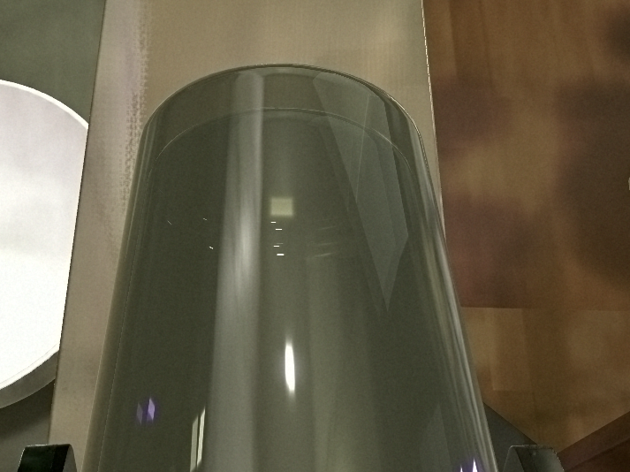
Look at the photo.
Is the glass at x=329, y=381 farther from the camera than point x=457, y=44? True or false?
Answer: false
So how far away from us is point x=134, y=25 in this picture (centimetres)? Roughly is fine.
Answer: Roughly 22 cm from the viewpoint.
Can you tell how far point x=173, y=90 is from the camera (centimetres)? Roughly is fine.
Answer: Close to 21 cm.
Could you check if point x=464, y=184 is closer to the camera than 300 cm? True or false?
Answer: true
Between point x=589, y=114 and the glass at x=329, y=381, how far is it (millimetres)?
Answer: Roughly 1406 mm.
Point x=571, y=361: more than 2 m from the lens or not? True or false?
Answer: false
